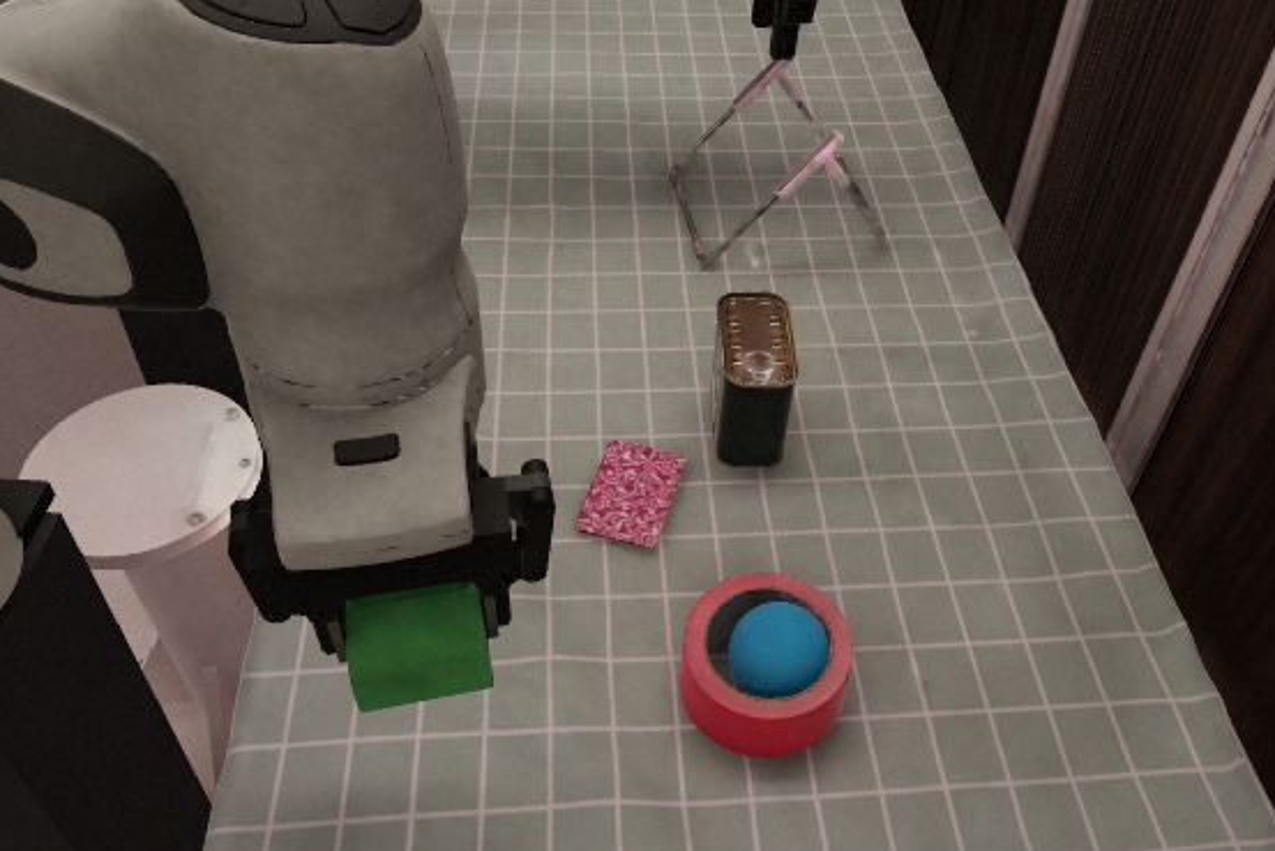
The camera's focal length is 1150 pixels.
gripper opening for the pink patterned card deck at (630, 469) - 2.2 inches
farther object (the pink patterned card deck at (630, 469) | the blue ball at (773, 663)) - the pink patterned card deck
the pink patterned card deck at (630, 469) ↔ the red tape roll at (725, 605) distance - 6.1 inches
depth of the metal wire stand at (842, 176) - 37.8 inches
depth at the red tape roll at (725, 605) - 27.8 inches
